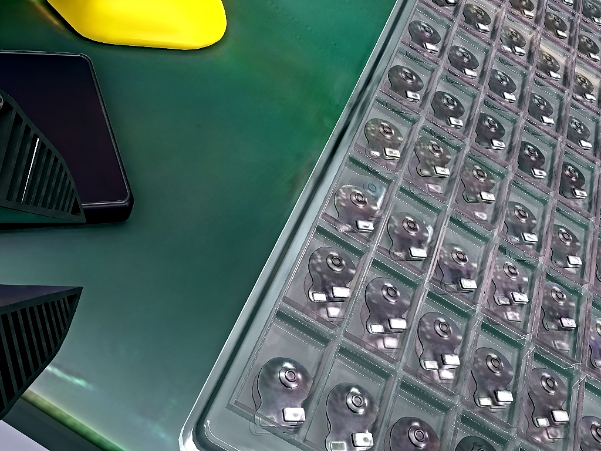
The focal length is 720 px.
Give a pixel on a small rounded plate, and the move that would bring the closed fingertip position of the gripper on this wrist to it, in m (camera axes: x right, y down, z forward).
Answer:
[348, 416], offset (0.085, 0.061, 0.078)

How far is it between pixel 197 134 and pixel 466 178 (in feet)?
0.448

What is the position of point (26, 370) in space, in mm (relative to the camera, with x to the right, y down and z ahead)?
(-59, 31, 156)

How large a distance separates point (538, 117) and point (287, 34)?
0.153m

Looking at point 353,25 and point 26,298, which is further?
point 353,25

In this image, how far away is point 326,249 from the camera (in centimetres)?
29.7

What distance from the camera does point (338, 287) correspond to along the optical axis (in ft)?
0.944

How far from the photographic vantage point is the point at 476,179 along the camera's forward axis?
1.186ft

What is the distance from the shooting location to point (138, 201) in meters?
0.281

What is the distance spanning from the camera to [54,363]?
0.233m

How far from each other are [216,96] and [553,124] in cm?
20.4

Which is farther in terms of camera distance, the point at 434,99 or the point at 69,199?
the point at 434,99

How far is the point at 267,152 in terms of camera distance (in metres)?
0.324

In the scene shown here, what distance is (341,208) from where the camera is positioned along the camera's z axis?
31.3cm

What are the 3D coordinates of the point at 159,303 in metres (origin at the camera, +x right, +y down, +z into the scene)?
(-0.051, 0.028, 0.261)

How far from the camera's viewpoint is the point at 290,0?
1.289 feet

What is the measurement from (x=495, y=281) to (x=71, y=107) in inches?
7.76

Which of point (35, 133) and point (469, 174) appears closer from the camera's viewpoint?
point (35, 133)
